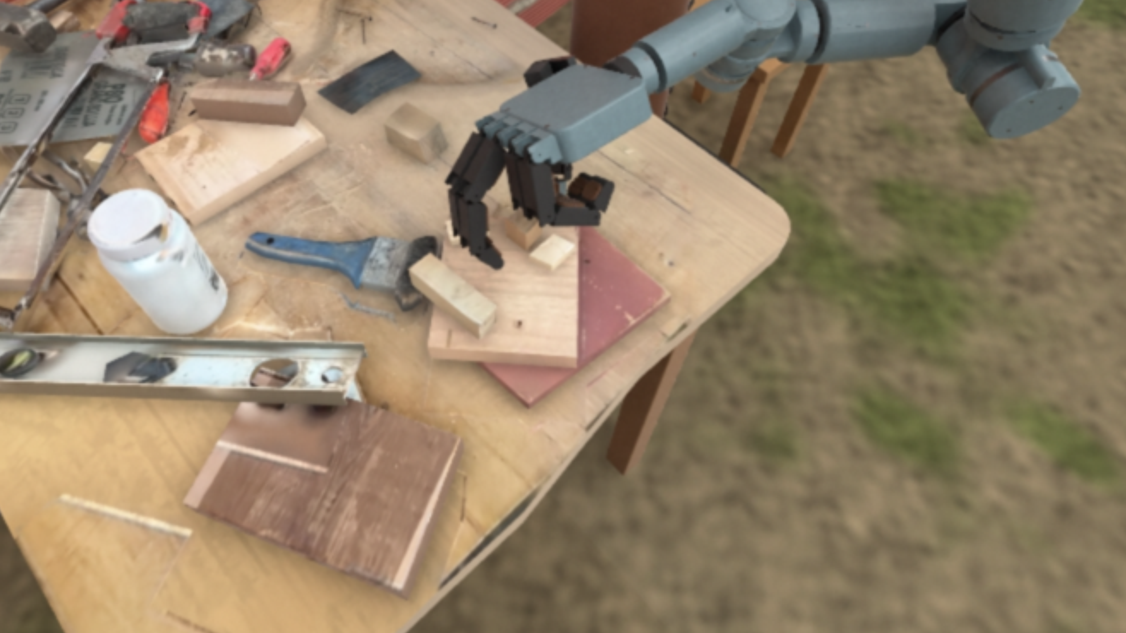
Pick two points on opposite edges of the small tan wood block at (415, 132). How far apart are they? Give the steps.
Real size ≈ 7.3 cm
Endpoints: (388, 116), (444, 150)
Size in the image = √((444 − 388)² + (150 − 116)²) = 66 px
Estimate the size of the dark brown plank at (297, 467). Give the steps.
Real size ≈ 19.4 cm
Endpoints: (219, 438), (438, 519)
Size in the image = √((438 − 219)² + (519 − 438)²) = 233 px
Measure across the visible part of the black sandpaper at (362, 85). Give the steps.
Real size ≈ 11.1 cm
Endpoints: (332, 103), (406, 61)
Size in the image = √((406 − 332)² + (103 − 61)²) = 85 px
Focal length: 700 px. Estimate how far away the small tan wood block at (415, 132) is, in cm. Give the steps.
Depth = focal length × real size ÷ size in the image = 700 × 7.3 ÷ 66 = 77.4 cm
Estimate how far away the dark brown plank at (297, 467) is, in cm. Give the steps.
Depth = focal length × real size ÷ size in the image = 700 × 19.4 ÷ 233 = 58.3 cm
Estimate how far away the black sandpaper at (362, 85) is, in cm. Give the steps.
Depth = focal length × real size ÷ size in the image = 700 × 11.1 ÷ 85 = 91.4 cm
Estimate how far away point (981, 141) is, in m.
1.759
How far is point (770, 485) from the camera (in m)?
1.303
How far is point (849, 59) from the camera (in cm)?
67.1
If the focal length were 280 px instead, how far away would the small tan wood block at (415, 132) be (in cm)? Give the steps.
Depth = focal length × real size ÷ size in the image = 280 × 7.3 ÷ 66 = 31.0 cm
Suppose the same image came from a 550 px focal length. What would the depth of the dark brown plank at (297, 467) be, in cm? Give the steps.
Depth = focal length × real size ÷ size in the image = 550 × 19.4 ÷ 233 = 45.8 cm
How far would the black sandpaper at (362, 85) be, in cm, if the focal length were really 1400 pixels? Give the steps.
Depth = focal length × real size ÷ size in the image = 1400 × 11.1 ÷ 85 = 182.8 cm
